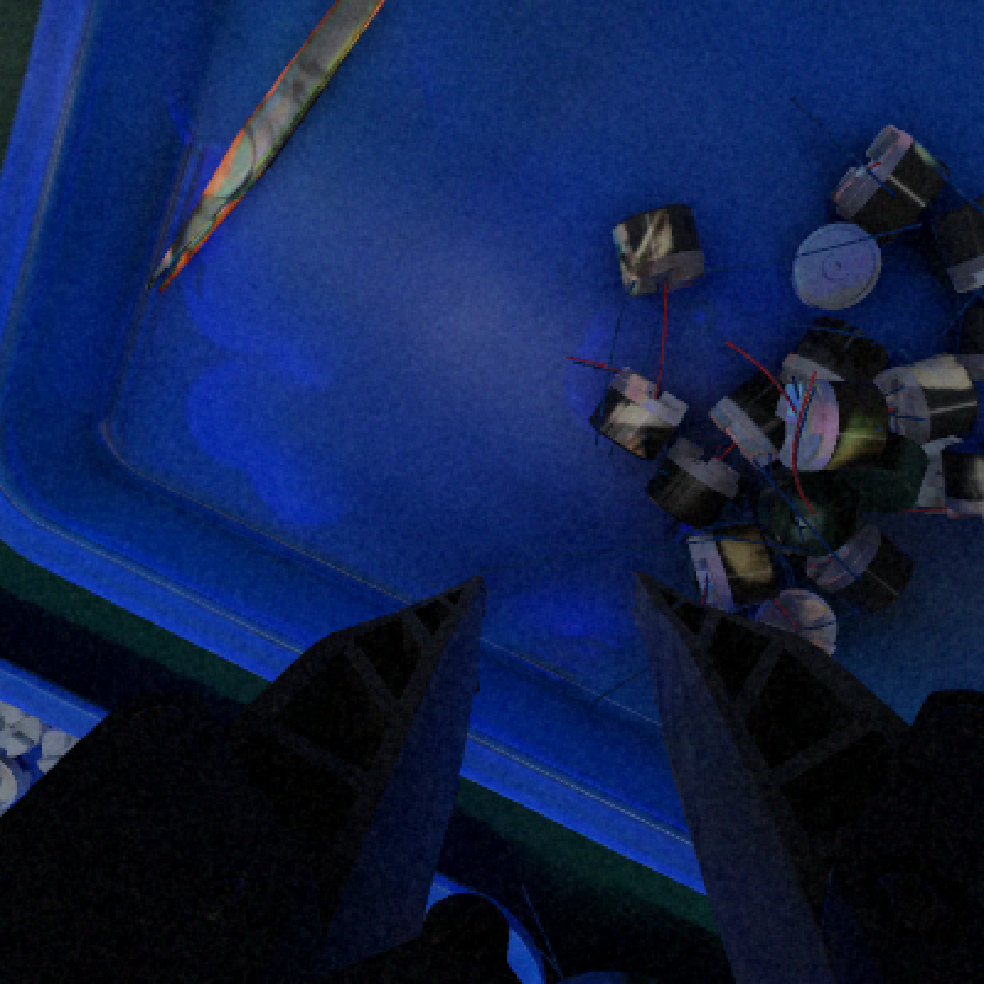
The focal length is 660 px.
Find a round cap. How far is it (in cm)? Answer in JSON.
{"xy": [832, 276], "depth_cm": 15.9}
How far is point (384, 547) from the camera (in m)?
0.19
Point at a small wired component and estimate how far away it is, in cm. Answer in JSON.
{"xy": [808, 493], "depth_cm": 14.8}
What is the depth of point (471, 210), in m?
0.17
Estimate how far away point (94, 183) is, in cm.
16.2
